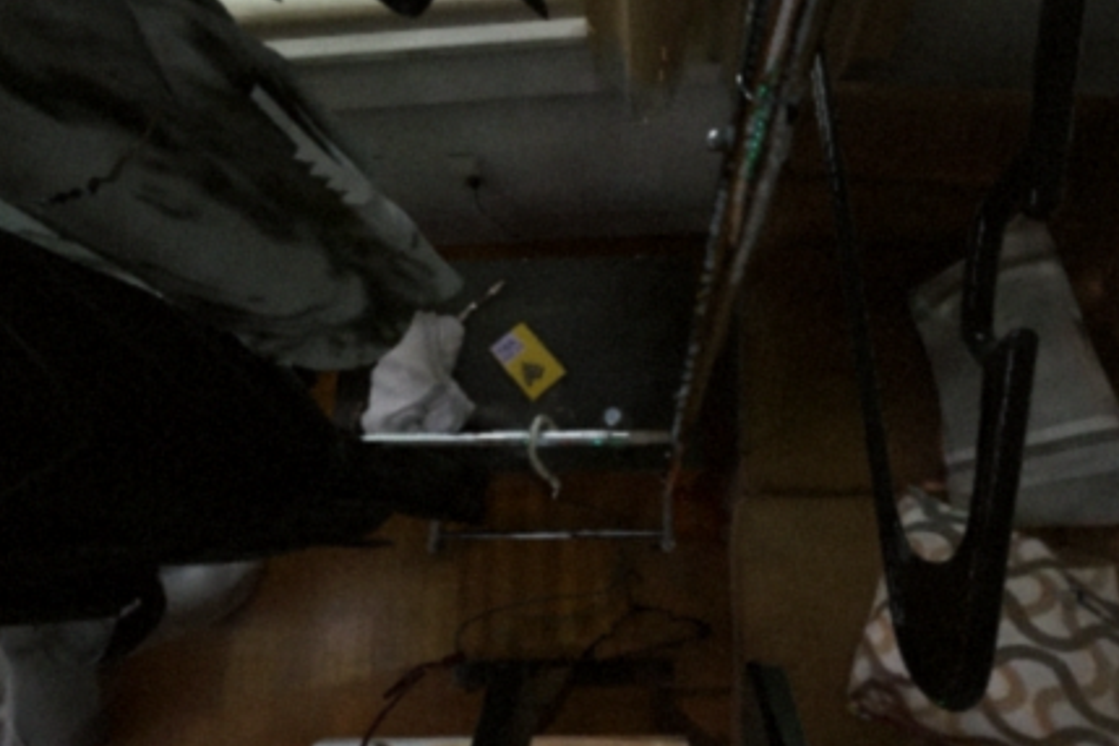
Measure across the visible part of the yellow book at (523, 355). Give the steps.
Real size ≈ 17.7 cm
Opposite edges: (506, 335), (551, 388)
Apparent size = √((551 - 506)² + (388 - 335)²) = 70 px
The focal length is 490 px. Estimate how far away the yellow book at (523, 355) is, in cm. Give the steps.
Distance = focal length · real size / apparent size = 490 · 17.7 / 70 = 123.9 cm
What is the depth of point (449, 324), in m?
1.225
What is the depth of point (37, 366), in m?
0.381
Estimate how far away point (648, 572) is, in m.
1.535
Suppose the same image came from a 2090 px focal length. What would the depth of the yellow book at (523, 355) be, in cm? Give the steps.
Distance = focal length · real size / apparent size = 2090 · 17.7 / 70 = 528.5 cm
